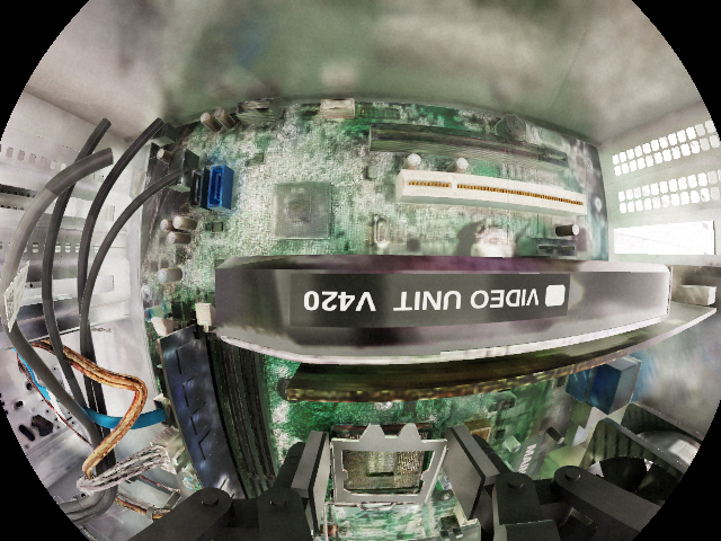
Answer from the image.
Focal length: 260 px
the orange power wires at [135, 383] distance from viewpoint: 7.2 centimeters
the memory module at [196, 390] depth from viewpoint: 8.0 centimeters
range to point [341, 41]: 6.0 centimeters
